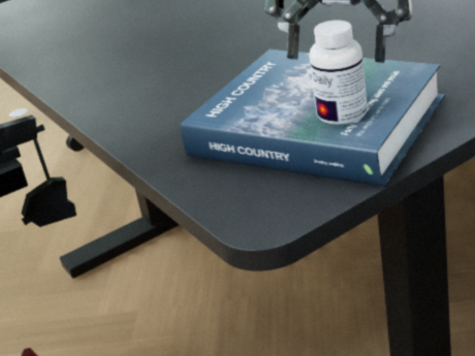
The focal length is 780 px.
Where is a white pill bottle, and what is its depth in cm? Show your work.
Pixel: (326, 64)
Edges: (335, 48), (343, 123)
Span in pixels = √((343 - 335)² + (123 - 48)²) = 75 px
Physical span ≈ 8.2 cm
Depth = focal length · physical span / span in pixels = 780 · 8.2 / 75 = 85.3 cm
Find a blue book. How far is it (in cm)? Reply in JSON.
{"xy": [277, 126], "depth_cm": 83.4}
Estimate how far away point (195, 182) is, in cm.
83.2
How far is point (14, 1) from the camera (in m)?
1.482
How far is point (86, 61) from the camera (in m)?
1.173
